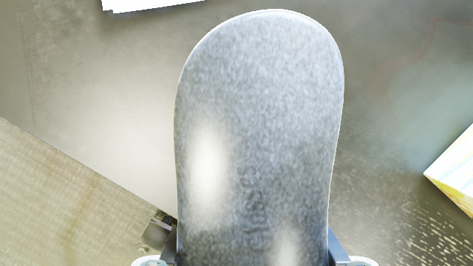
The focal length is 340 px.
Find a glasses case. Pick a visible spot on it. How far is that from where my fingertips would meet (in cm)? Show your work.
Where the fingertips would meet: at (250, 239), depth ≈ 18.5 cm
Glasses case: at (263, 72), depth ≈ 13.2 cm
Ahead = object depth − fingertip depth = 13.2 − 18.5 = -5.3 cm
Right of the fingertips ≈ 0.3 cm
Down from the fingertips ≈ -8.1 cm
Total distance = √(ahead² + right² + down²) = √((-5.3)² + 0.3² + (-8.1)²) = 9.7 cm
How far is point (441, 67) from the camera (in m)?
0.274
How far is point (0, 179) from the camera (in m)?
1.036
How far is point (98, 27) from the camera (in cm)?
26.9
